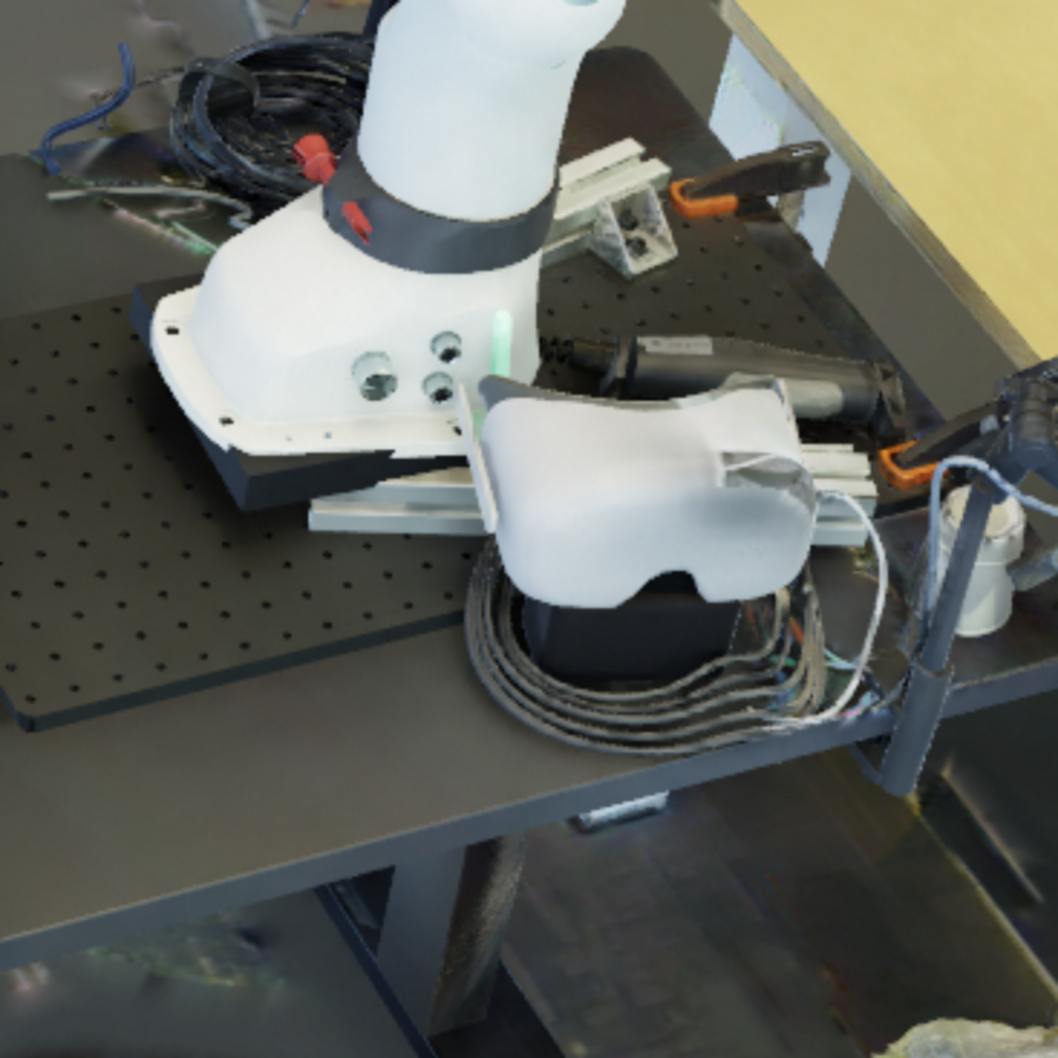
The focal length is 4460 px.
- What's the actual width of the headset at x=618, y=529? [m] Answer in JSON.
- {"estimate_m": 0.18}
